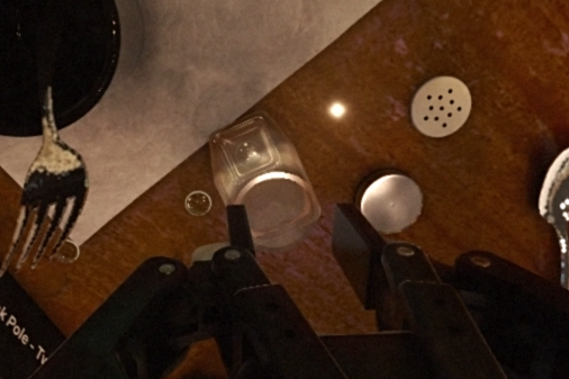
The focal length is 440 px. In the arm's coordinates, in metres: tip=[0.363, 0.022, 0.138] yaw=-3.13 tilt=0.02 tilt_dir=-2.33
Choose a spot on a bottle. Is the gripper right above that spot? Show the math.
Bottle: at (273, 206)
Where the gripper would land: (253, 151)
Offset right in the picture ≈ 0.007 m
Offset up in the picture ≈ -0.019 m
Picture right, in the arm's axes = (cos(yaw), sin(yaw)) = (cos(-3.13), sin(-3.13)) = (-1.000, -0.012)
Picture up, in the arm's axes = (-sin(yaw), cos(yaw)) = (0.012, -1.000)
Move = offset right × picture right + offset up × picture up = 0.007 × (-1.000, -0.012) + (-0.019) × (0.012, -1.000) = (-0.007, 0.019) m
New position = tip + move = (0.363, 0.022) + (-0.007, 0.019) = (0.356, 0.041) m
Distance to move = √((-0.007)² + 0.019²) = 0.02025 m
Lined up (within 0.02 m)? 0.02025 ≥ 0.02, so no
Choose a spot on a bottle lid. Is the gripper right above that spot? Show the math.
Bottle lid: at (373, 193)
Where the gripper would land: (253, 151)
Offset right in the picture ≈ 0.080 m
Offset up in the picture ≈ -0.030 m
Picture right, in the arm's axes = (cos(yaw), sin(yaw)) = (cos(-3.13), sin(-3.13)) = (-1.000, -0.012)
Picture up, in the arm's axes = (-sin(yaw), cos(yaw)) = (0.012, -1.000)
Move = offset right × picture right + offset up × picture up = 0.080 × (-1.000, -0.012) + (-0.030) × (0.012, -1.000) = (-0.080, 0.029) m
New position = tip + move = (0.363, 0.022) + (-0.080, 0.029) = (0.283, 0.051) m
Distance to move = √((-0.080)² + 0.029²) = 0.085 m
Lined up (within 0.02 m)? 0.085 ≥ 0.02, so no
